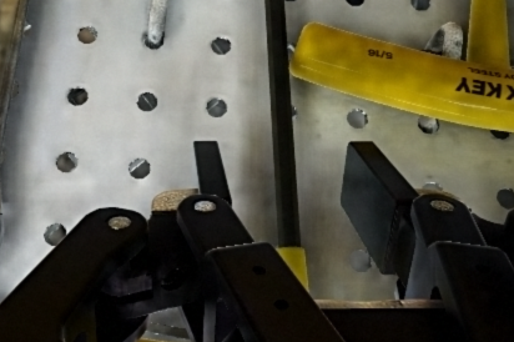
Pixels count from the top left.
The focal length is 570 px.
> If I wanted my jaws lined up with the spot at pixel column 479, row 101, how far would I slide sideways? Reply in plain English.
The horizontal offset in the image from the tool tip to the spot at pixel column 479, row 101 is 2.6 inches right.
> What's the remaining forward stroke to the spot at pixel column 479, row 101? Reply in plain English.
The fingertips would draw even with the spot at pixel column 479, row 101 after a forward move of 0.6 inches.
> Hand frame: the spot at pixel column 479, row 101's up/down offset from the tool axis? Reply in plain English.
In the wrist view, the vertical jog that puts the tool tip in line with the spot at pixel column 479, row 101 is 0.6 inches up.
